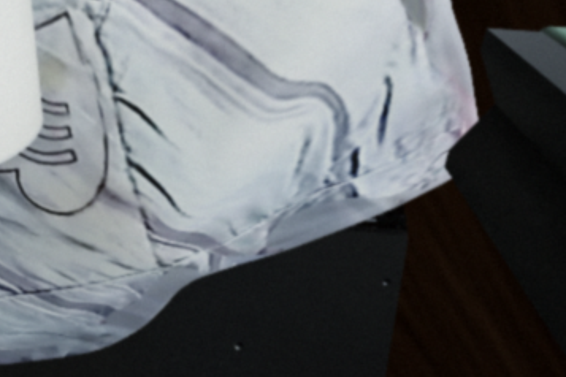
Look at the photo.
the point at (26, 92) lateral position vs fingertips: left 5 cm
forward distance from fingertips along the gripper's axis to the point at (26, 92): 6 cm
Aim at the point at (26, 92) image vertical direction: down
